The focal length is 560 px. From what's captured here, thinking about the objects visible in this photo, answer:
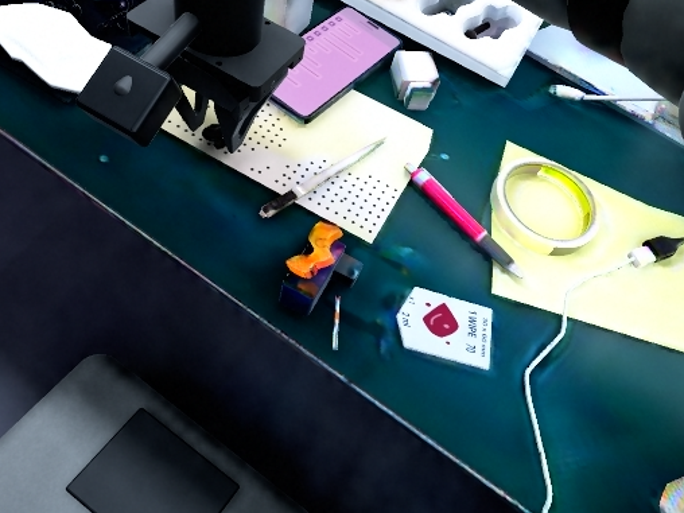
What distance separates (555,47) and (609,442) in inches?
16.20

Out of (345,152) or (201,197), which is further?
(345,152)

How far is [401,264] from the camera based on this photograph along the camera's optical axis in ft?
1.440

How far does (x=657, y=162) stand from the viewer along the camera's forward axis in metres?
0.556

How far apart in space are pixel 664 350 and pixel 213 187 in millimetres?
382

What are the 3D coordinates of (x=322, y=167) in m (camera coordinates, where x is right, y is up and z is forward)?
(-0.016, 0.075, 0.469)

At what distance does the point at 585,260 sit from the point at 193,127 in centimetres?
34.3

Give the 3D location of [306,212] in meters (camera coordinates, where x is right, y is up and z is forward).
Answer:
(-0.029, 0.036, 0.447)

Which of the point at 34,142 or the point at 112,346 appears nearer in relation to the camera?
the point at 34,142

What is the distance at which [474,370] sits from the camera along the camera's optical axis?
0.405 metres

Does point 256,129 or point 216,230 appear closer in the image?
point 216,230

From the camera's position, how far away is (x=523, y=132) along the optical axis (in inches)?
21.29

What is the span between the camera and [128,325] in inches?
44.44

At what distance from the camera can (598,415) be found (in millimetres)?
405

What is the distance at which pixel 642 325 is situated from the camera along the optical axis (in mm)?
450

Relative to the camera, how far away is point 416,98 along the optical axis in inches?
20.17

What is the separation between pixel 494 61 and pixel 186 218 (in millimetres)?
323
